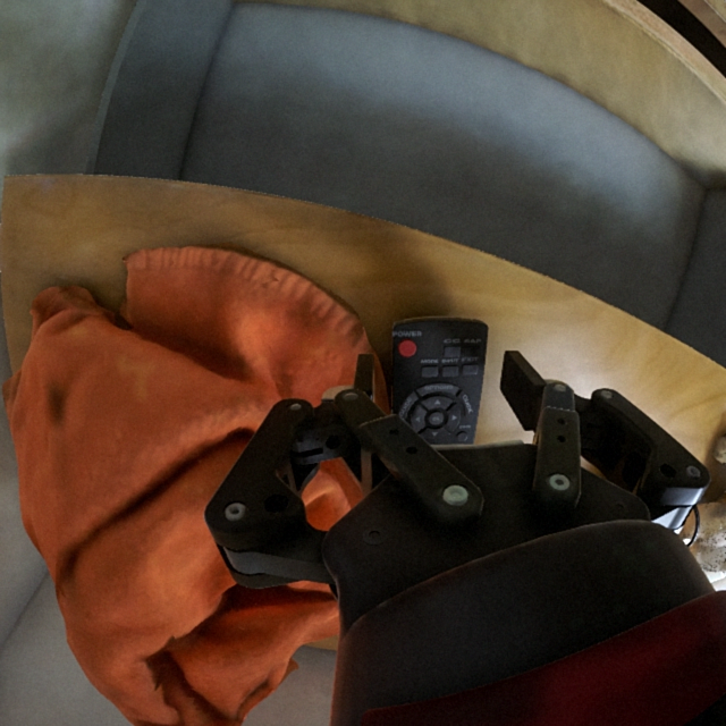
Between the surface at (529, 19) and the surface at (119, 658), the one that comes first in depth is the surface at (119, 658).
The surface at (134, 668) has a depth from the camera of 10.9cm.
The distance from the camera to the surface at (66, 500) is 11.0cm.
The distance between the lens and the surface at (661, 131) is 26.8cm.
